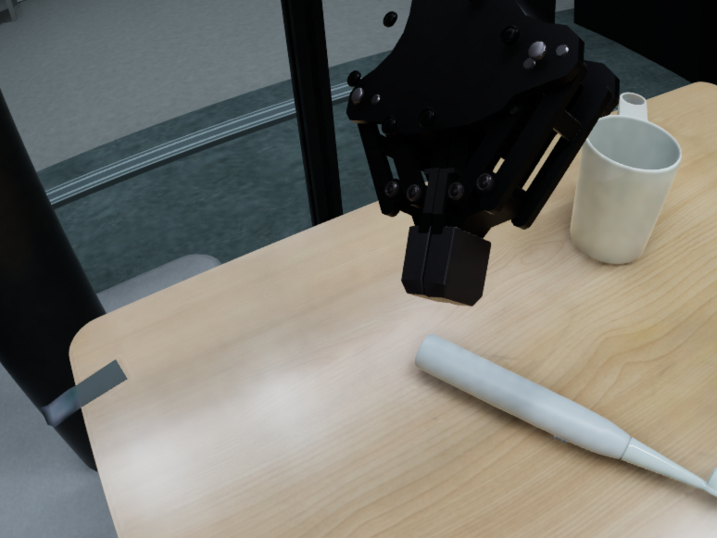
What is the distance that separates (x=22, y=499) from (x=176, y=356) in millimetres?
460

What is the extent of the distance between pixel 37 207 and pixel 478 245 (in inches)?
17.06

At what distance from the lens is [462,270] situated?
6.50 inches

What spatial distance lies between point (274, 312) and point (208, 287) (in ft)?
0.204

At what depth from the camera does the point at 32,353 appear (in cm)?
51.2

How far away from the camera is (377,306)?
43.3 centimetres

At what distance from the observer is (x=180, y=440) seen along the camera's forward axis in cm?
36.2

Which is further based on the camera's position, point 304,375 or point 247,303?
point 247,303

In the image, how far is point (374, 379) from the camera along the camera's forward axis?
0.388 meters

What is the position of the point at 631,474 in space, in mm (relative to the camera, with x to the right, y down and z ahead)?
(165, 124, 322)

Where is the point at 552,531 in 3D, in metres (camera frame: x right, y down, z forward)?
(0.109, 0.148, 0.303)

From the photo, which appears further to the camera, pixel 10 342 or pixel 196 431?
pixel 10 342

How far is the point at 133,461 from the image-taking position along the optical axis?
35.2cm

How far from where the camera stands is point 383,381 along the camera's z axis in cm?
38.7

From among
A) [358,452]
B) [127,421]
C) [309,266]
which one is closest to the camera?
[358,452]

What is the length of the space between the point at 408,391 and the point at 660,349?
183mm

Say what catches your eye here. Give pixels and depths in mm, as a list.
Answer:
- white electric toothbrush (436, 356): 370 mm
- white cup (620, 184): 389 mm

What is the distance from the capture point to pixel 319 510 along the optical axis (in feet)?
1.065
